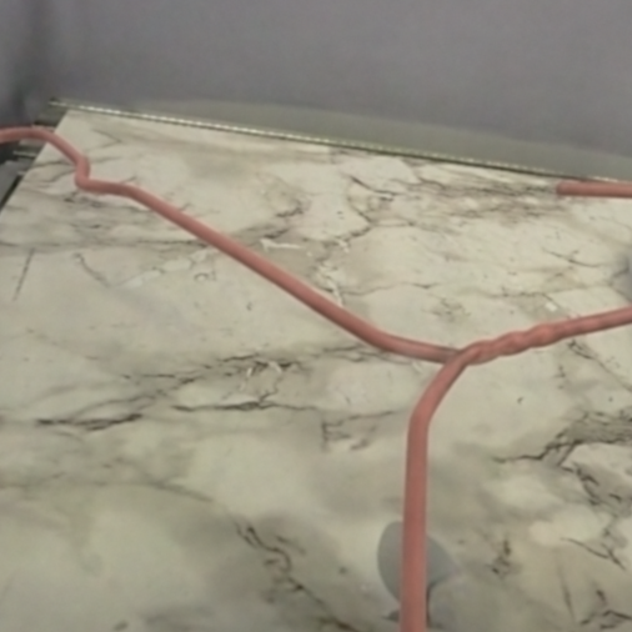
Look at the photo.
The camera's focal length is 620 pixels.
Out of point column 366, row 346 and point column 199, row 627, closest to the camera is point column 199, row 627.
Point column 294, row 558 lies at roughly 18 centimetres from the camera.
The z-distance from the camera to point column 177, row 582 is 17 centimetres.
